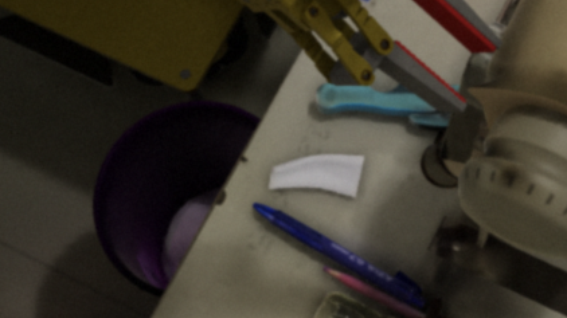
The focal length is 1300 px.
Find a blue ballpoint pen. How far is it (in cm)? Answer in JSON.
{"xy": [324, 246], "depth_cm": 89.2}
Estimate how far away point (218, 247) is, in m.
0.908
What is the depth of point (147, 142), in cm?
155.6
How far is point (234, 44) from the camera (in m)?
1.764
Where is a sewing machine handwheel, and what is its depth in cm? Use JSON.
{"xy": [555, 188], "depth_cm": 69.2}
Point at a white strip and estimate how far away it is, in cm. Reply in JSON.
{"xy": [347, 172], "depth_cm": 91.6}
